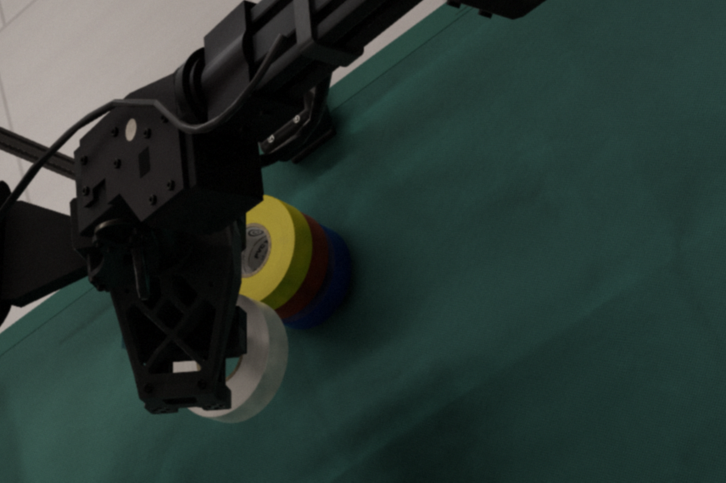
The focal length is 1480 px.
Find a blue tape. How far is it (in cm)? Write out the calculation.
Pixel: (327, 291)
Opposite edges: (304, 329), (340, 236)
Span in pixels = √((340 - 304)² + (329 - 236)²) = 100 px
Actual span ≈ 6.7 cm
Distance from the camera = focal length × actual span / span in pixels = 1480 × 6.7 / 100 = 99.2 cm
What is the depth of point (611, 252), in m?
0.883
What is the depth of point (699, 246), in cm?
85.0
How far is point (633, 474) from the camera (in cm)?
83.3
